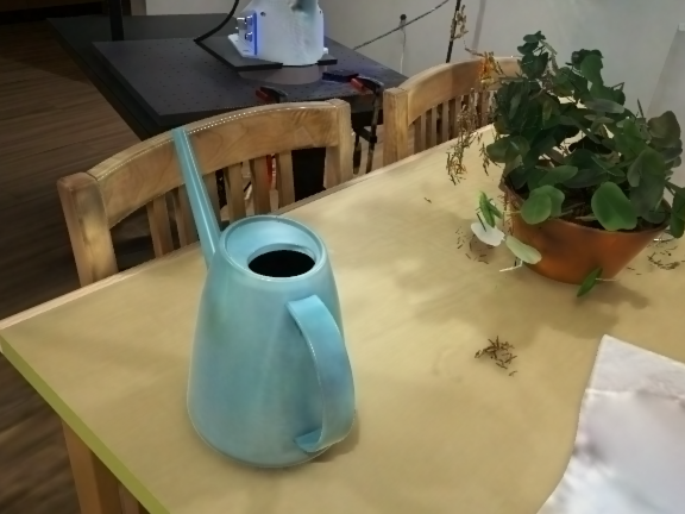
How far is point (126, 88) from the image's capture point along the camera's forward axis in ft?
3.800

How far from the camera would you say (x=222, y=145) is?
0.850 m

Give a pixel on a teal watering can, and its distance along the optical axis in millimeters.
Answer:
(257,269), 549 millimeters

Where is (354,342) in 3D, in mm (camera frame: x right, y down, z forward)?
(13, 88, 651)

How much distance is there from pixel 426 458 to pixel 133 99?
86.4 centimetres

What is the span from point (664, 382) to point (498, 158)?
0.351m

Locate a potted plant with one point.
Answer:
[589, 243]

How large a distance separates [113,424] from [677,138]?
67.0 cm

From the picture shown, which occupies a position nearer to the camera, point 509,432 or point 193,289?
point 509,432

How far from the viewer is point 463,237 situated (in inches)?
33.73

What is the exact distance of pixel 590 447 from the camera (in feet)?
1.806

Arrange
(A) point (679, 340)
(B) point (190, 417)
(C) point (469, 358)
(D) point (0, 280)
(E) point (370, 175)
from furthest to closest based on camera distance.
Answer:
(D) point (0, 280) → (E) point (370, 175) → (A) point (679, 340) → (C) point (469, 358) → (B) point (190, 417)

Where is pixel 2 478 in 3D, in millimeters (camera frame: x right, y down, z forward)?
(-709, 463, 1327)

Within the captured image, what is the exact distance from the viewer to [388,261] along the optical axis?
78.9cm

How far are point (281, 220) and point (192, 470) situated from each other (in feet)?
0.690

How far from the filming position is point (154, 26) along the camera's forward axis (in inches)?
61.84

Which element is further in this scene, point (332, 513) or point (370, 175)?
point (370, 175)

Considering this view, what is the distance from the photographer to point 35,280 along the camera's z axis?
191.7 cm

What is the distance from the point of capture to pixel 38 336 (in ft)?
2.032
